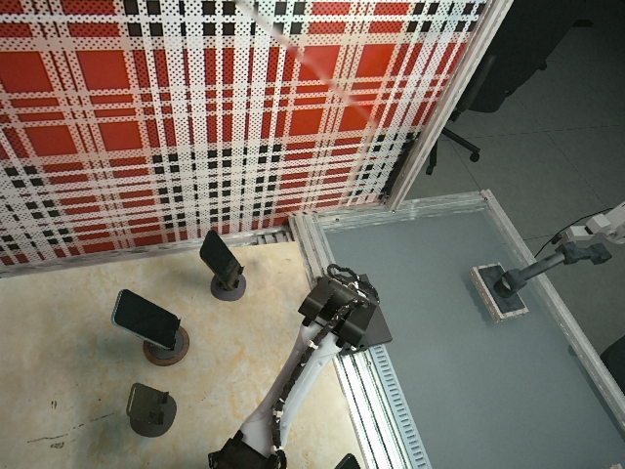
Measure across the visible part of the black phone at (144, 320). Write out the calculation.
Physical size ≈ 7.2 cm
Edges: (138, 336), (153, 303)
Size in the image = √((153 − 138)² + (336 − 303)²) = 36 px
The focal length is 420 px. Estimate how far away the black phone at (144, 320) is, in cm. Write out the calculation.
Distance from the camera = focal length × physical size ÷ size in the image = 420 × 7.2 ÷ 36 = 84.0 cm
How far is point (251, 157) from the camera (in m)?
0.94
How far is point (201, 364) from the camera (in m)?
0.90
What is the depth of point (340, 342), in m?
0.55
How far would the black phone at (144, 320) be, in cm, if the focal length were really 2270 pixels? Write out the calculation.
Distance from the camera = focal length × physical size ÷ size in the image = 2270 × 7.2 ÷ 36 = 454.0 cm
